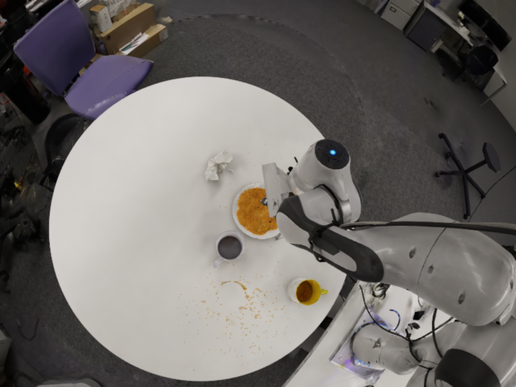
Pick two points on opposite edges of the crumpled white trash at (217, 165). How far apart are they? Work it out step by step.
Real span ≈ 9.6 cm
Opposite edges: (204, 172), (231, 160)
Apparent span = √((231 - 204)² + (172 - 160)²) = 30 px
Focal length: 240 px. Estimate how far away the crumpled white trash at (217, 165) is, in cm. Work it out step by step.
Distance from the camera = focal length × real span / apparent span = 240 × 9.6 / 30 = 76.8 cm
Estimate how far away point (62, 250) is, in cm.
64.6
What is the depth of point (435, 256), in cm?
20.2
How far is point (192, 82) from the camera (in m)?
0.926
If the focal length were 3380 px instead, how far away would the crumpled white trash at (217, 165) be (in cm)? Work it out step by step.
Distance from the camera = focal length × real span / apparent span = 3380 × 9.6 / 30 = 1081.6 cm
